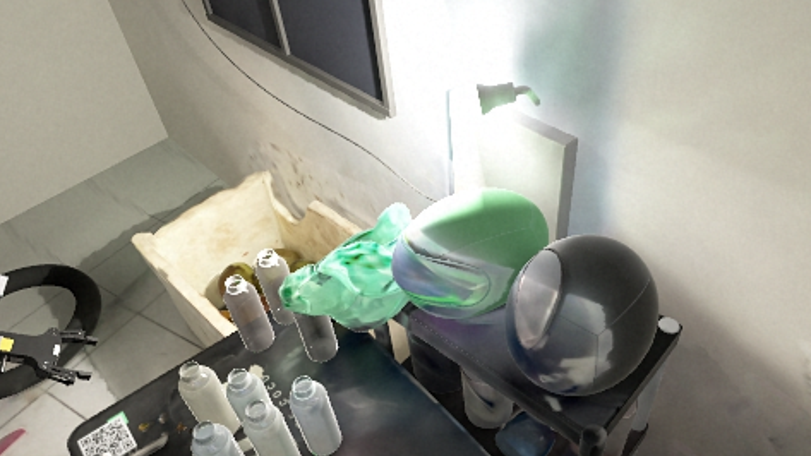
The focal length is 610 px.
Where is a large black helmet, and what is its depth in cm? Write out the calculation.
Position in the image: (561, 294)
Edges: (523, 373), (639, 257)
Size in the image = sqrt((639 - 523)^2 + (373 - 257)^2) = 164 px
Real size ≈ 26.3 cm
Distance = focal length * real size / size in the image = 610 * 26.3 / 164 = 97.8 cm
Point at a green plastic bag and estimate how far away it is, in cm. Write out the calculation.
Position in the image: (359, 270)
Edges: (337, 247), (387, 320)
Size in the image = sqrt((387 - 337)^2 + (320 - 247)^2) = 88 px
Real size ≈ 17.5 cm
Distance = focal length * real size / size in the image = 610 * 17.5 / 88 = 121.3 cm
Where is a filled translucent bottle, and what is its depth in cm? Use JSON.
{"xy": [268, 444], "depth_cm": 105.1}
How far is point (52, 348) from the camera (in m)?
1.04
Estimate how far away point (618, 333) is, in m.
0.92
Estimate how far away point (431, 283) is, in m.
1.06
